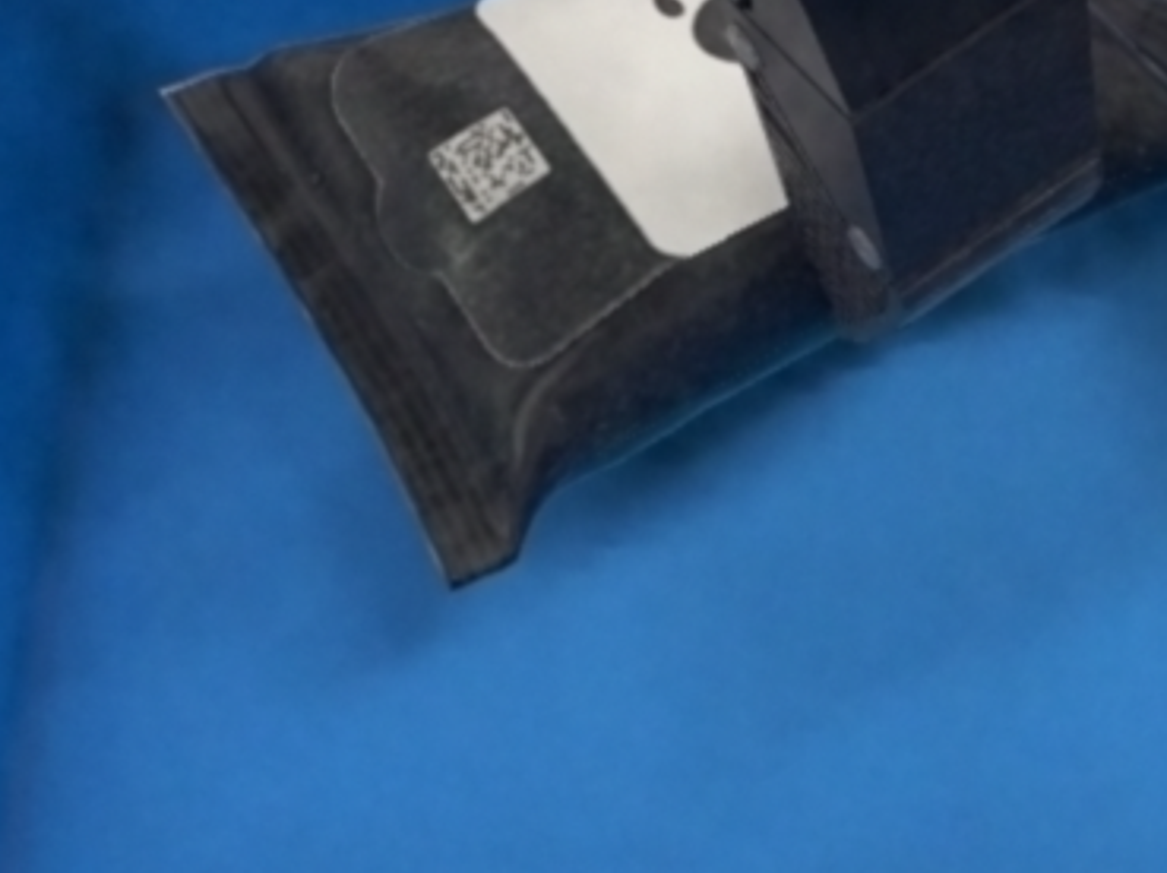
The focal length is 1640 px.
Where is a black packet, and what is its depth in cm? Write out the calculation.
Location: (488, 286)
Edges: (425, 16), (667, 435)
Span in pixels = sqrt((667 - 425)**2 + (435 - 16)**2) = 484 px
Real span ~ 6.5 cm
Distance from the camera = focal length * real span / span in pixels = 1640 * 6.5 / 484 = 22.0 cm
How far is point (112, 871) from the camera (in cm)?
21.8
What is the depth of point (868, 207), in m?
0.159
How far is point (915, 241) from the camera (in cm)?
16.6
